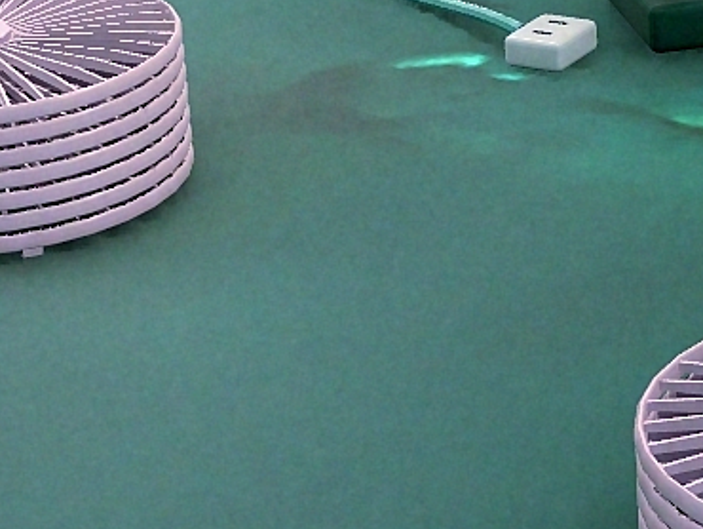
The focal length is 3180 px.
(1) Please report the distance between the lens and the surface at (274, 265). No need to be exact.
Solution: Approximately 1.01 meters.
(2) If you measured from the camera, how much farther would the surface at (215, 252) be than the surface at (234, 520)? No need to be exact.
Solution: Approximately 0.17 meters.
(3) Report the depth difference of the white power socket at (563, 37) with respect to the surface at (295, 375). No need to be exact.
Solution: Approximately 0.22 meters.
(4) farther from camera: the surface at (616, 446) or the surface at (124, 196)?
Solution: The surface at (124, 196).
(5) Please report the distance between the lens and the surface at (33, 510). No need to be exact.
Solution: Approximately 0.87 meters.
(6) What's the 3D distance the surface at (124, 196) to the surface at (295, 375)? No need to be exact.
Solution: Approximately 0.13 meters.
